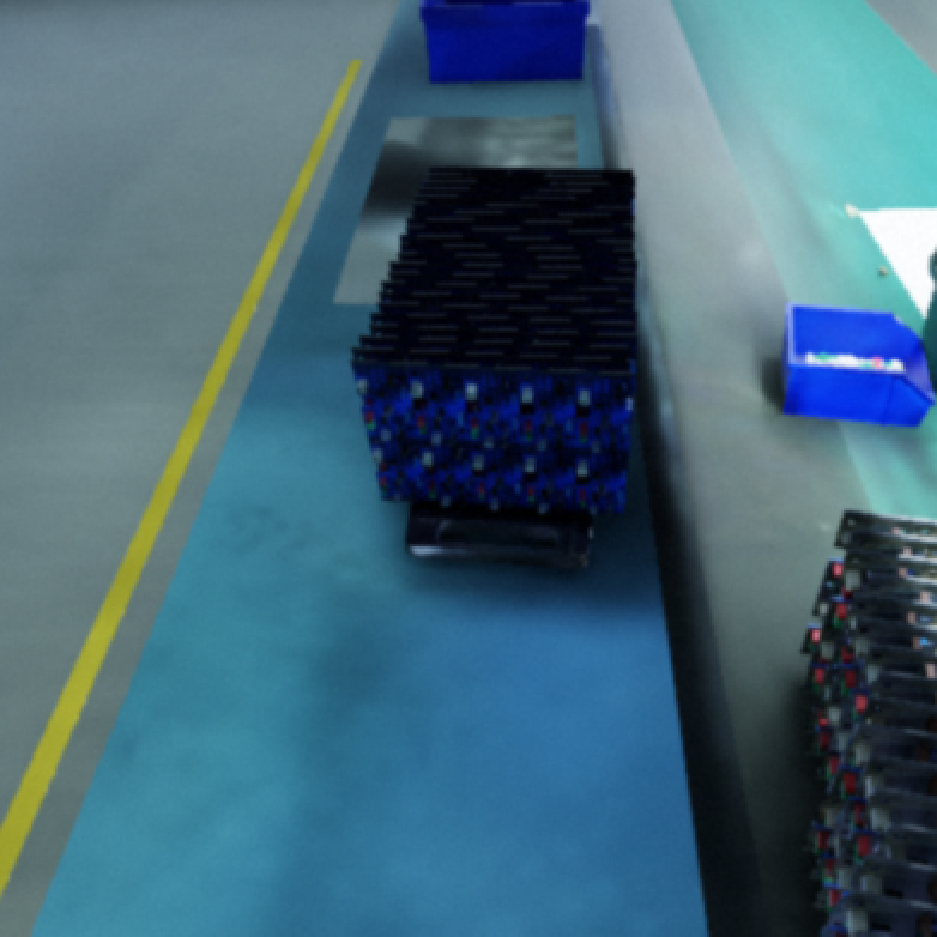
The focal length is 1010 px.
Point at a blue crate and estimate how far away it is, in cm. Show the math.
Location: (485, 39)
Opposite edges: (419, 17), (589, 13)
Apparent span = √((589 − 419)² + (17 − 13)²) = 170 px
Actual span ≈ 27.6 cm
Depth = focal length × actual span / apparent span = 1010 × 27.6 / 170 = 164.0 cm
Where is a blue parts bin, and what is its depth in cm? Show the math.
Location: (851, 336)
Opposite edges: (781, 359), (927, 371)
Apparent span = √((927 − 781)² + (371 − 359)²) = 146 px
Actual span ≈ 13.3 cm
Depth = focal length × actual span / apparent span = 1010 × 13.3 / 146 = 92.0 cm
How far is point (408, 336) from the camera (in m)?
0.76
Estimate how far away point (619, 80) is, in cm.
169.8
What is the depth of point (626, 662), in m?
0.72
